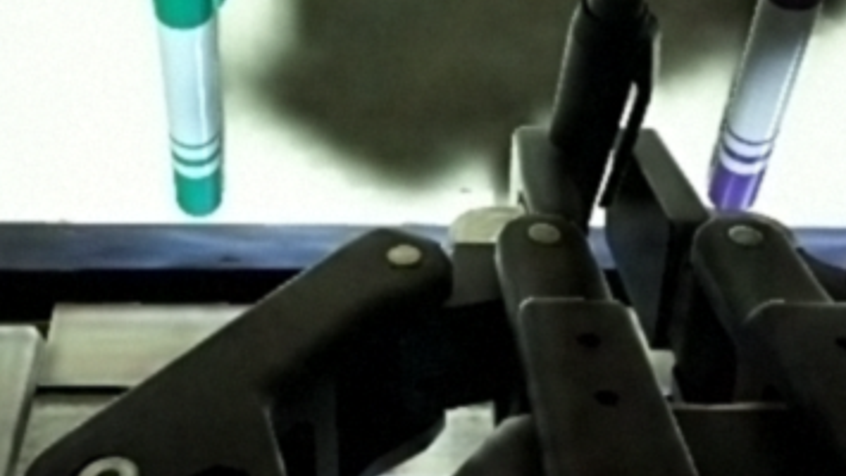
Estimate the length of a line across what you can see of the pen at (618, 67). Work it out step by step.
Actual size ≈ 1.3 cm
Edge pixels: (564, 56), (657, 75)
Size in the image = √((657 − 564)² + (75 − 56)²) = 95 px
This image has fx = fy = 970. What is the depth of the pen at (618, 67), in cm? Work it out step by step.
Depth = focal length × actual size / size in the image = 970 × 1.3 / 95 = 13.3 cm
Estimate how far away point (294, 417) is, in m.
0.101
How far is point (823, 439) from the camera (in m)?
0.087
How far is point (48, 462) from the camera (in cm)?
8.6
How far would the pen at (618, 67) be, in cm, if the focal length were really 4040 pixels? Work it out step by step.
Depth = focal length × actual size / size in the image = 4040 × 1.3 / 95 = 55.3 cm
